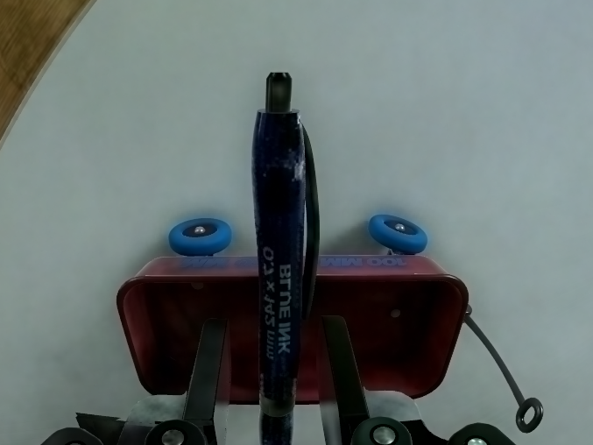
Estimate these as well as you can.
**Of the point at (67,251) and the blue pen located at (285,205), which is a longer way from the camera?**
point at (67,251)

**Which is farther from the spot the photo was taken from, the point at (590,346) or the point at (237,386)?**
point at (590,346)

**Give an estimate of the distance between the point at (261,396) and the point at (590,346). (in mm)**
197

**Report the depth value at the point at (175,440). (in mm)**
64

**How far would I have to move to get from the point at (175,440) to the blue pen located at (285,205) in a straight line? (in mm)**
50

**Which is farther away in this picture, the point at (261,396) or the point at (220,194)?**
point at (220,194)

